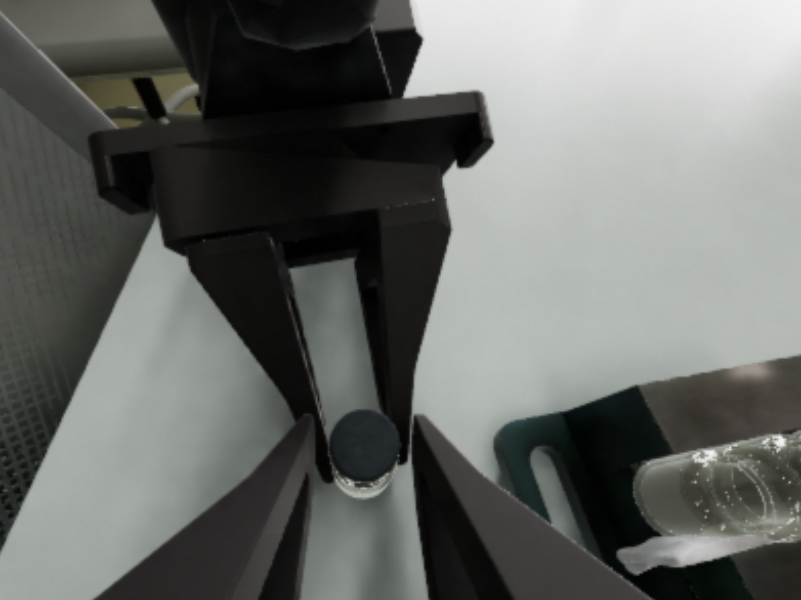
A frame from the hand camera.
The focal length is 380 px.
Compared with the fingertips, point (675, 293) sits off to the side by 15 cm right.
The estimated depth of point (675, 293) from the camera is 18 cm.
